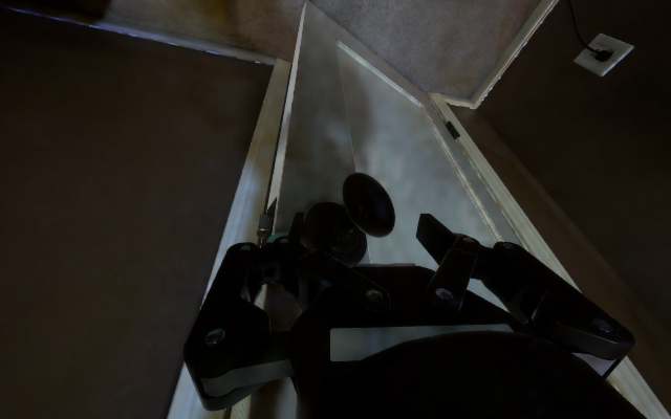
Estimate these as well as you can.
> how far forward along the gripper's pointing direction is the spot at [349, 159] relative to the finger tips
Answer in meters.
Around 0.140 m
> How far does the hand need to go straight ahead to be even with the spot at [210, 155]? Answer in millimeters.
Around 342 mm
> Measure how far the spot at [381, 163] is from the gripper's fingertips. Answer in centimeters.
Around 22.1 cm
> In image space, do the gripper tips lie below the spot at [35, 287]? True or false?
False
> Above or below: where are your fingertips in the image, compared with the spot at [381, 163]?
Below
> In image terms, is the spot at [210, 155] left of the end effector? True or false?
True
